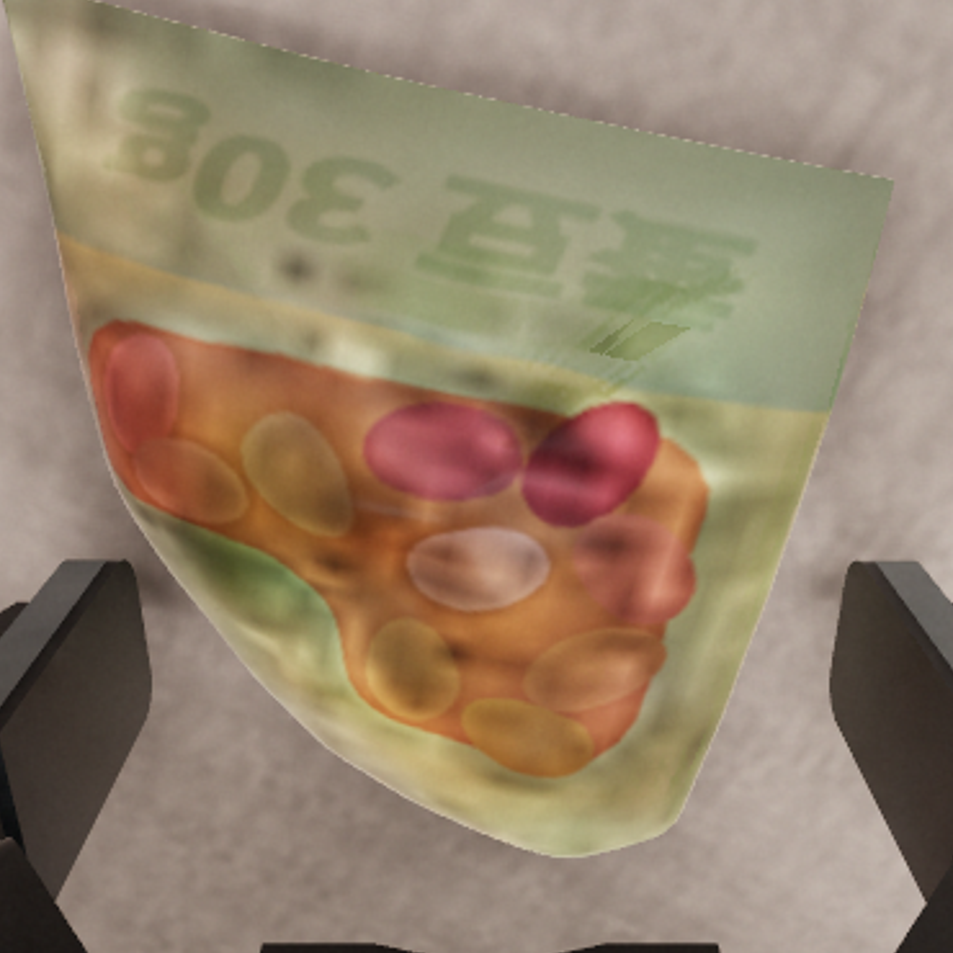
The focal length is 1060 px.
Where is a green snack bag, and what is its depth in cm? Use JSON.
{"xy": [516, 415], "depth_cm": 11.0}
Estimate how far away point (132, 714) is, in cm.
12.6
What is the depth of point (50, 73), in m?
0.109
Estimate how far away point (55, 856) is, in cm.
10.4
